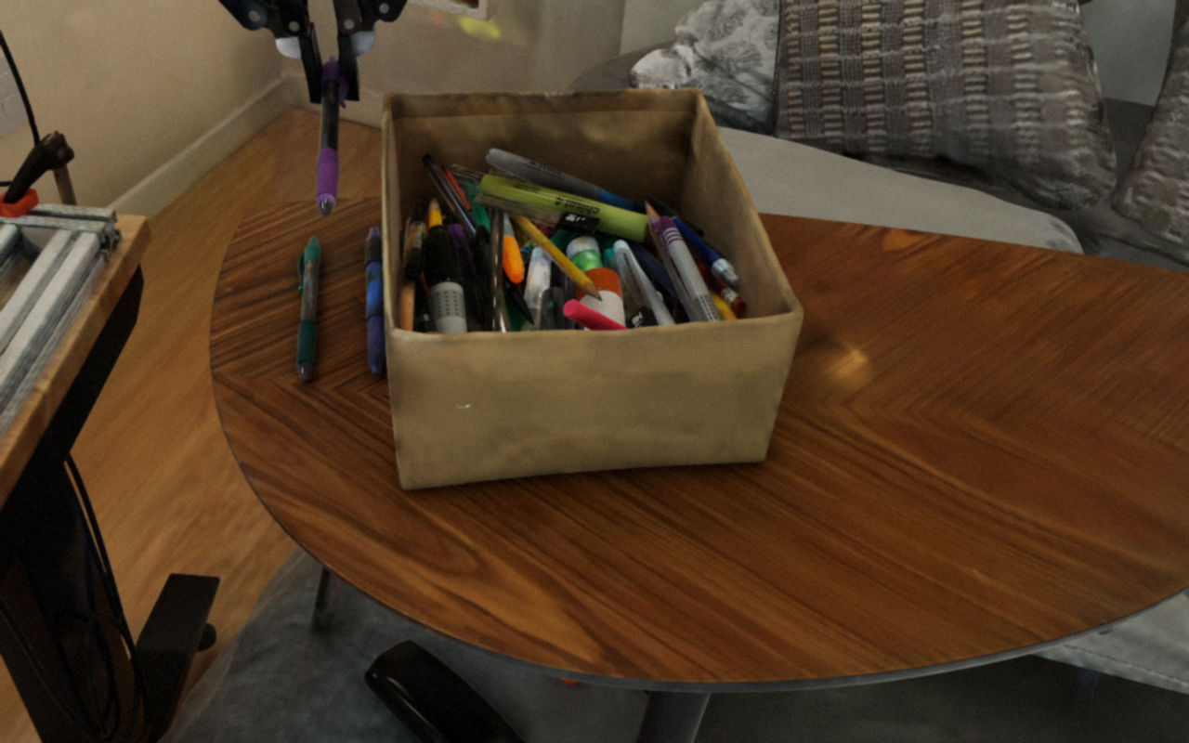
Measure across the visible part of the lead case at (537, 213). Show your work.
Real size: about 8.0 cm
Edge pixels: (473, 198), (596, 228)
Size in the image = sqrt((596 - 473)^2 + (228 - 198)^2) = 127 px
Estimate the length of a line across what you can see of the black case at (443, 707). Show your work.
Real size: about 6.5 cm
Edge pixels: (416, 737), (468, 681)
Size in the image = sqrt((468 - 416)^2 + (737 - 681)^2) = 76 px
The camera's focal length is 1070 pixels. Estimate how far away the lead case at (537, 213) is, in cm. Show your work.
Distance = focal length * real size / size in the image = 1070 * 8.0 / 127 = 67.4 cm
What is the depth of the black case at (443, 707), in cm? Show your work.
Distance = focal length * real size / size in the image = 1070 * 6.5 / 76 = 91.5 cm
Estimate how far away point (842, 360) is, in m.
0.659
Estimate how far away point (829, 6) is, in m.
1.614
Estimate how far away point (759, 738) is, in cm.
97.7
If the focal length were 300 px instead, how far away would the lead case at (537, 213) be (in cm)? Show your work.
Distance = focal length * real size / size in the image = 300 * 8.0 / 127 = 18.9 cm
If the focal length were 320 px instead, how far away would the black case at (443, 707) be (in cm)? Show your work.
Distance = focal length * real size / size in the image = 320 * 6.5 / 76 = 27.4 cm
